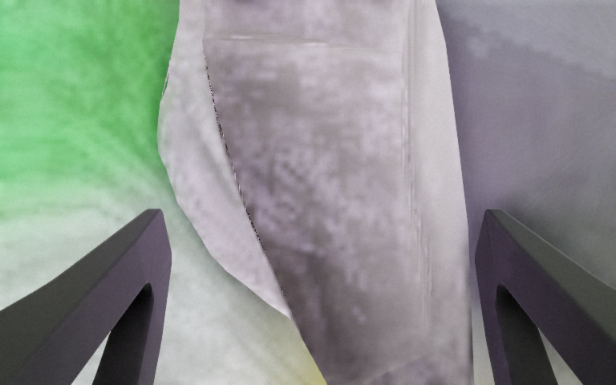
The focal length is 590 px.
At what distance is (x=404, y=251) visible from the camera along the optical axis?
7.2 centimetres

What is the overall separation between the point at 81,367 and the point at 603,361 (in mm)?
67

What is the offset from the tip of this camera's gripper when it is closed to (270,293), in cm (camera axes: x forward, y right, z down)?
(7.3, -1.5, 2.5)

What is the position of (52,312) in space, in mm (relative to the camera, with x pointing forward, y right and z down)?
(75, -33, 15)

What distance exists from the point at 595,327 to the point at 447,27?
6.2 cm

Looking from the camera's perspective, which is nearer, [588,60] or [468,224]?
[588,60]

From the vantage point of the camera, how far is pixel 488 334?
11.2 cm

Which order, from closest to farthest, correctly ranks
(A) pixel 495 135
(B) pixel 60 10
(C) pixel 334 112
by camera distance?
(C) pixel 334 112 < (A) pixel 495 135 < (B) pixel 60 10

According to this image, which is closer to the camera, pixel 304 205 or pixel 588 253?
pixel 304 205

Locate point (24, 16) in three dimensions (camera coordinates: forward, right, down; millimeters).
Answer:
(189, -91, -57)

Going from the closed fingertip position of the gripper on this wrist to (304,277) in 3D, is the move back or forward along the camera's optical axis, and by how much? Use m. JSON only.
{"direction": "back", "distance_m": 0.045}

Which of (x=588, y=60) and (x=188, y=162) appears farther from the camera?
(x=188, y=162)

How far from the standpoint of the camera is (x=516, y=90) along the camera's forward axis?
0.346 ft

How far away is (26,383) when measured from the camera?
0.065 m

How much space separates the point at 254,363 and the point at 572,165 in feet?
0.496

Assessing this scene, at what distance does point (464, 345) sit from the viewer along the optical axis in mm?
103

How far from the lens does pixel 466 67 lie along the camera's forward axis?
0.112 m

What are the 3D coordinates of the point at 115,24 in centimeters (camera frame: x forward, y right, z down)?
(19.4, -6.4, -5.5)

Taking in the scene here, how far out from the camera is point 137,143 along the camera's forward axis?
0.698 ft

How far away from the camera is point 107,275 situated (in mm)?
87

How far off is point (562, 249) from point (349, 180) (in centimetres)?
6.6

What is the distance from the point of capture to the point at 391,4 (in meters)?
0.068

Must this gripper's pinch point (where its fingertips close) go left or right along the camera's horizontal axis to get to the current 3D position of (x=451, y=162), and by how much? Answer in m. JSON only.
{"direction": "right", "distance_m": 0.019}

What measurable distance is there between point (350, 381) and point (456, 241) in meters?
0.030

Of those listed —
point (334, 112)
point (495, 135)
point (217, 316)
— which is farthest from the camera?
point (217, 316)

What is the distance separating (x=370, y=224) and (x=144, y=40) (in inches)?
5.91

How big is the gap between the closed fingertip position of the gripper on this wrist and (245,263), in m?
0.083
